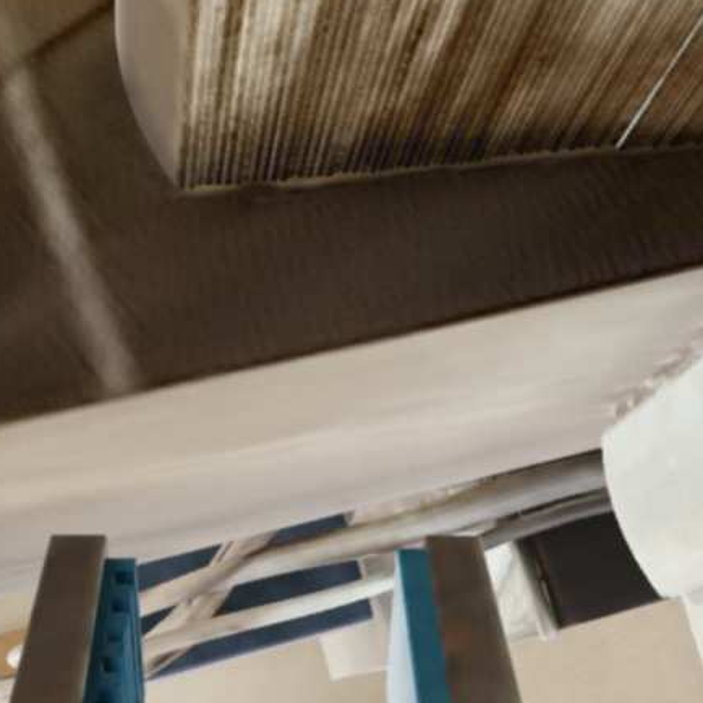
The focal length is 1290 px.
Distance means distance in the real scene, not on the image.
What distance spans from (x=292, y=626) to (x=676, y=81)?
2.699 ft

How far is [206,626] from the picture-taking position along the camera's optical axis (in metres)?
0.68

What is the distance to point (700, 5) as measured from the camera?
0.31m

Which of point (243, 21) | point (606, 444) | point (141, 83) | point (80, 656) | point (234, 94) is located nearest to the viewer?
point (80, 656)

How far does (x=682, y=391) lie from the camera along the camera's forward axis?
42.0 cm

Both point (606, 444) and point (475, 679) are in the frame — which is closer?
point (475, 679)

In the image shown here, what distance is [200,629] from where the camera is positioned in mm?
683

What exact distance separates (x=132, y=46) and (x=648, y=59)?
130 mm

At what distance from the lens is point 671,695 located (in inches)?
78.57

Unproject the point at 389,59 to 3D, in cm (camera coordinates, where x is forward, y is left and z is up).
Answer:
(30.6, -0.9, 6.9)

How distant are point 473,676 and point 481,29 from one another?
0.696 feet

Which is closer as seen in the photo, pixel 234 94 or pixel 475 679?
pixel 475 679

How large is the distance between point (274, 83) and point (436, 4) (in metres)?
0.04

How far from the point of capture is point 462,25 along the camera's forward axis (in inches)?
11.82

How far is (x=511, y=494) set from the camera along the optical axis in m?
0.70

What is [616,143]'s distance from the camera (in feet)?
1.22

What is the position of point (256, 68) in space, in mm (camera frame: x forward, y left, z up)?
(299, 22, 65)
